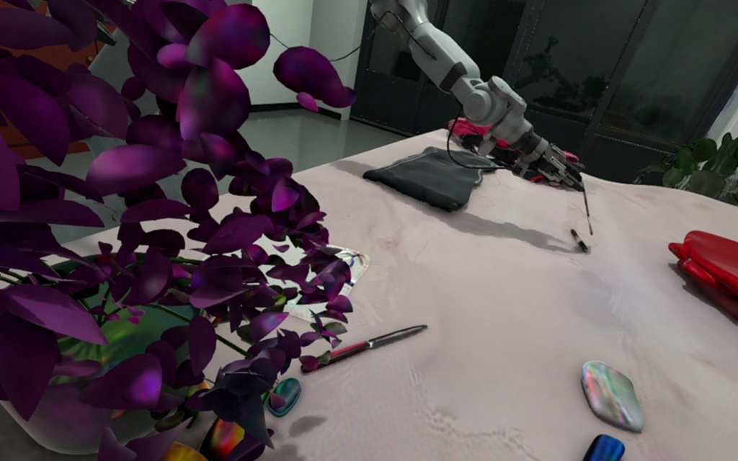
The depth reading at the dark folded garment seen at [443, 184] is 42.7 inches.
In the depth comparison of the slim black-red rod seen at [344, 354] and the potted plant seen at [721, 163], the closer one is the slim black-red rod.
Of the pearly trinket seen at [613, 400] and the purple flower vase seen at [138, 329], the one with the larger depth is the pearly trinket.
